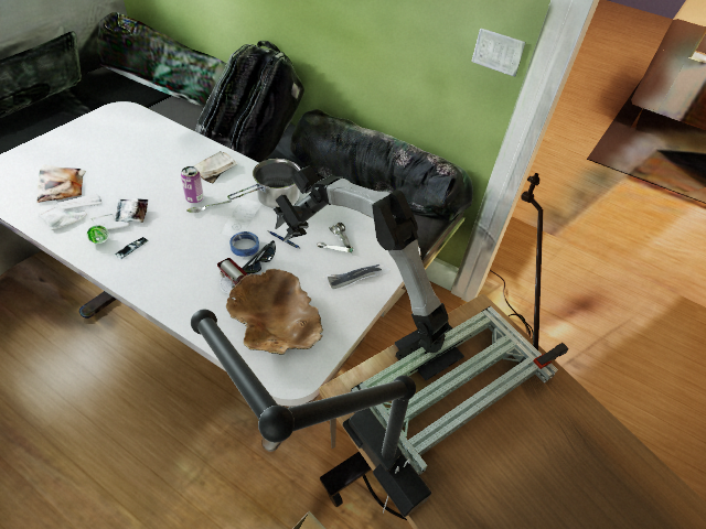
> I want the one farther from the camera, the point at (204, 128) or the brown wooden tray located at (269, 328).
The point at (204, 128) sits farther back.
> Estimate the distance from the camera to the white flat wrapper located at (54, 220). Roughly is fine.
Approximately 1.7 metres.
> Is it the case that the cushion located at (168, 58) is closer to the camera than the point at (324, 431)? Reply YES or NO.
NO
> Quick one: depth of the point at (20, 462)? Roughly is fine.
The camera is 1.9 metres from the point at (20, 462).
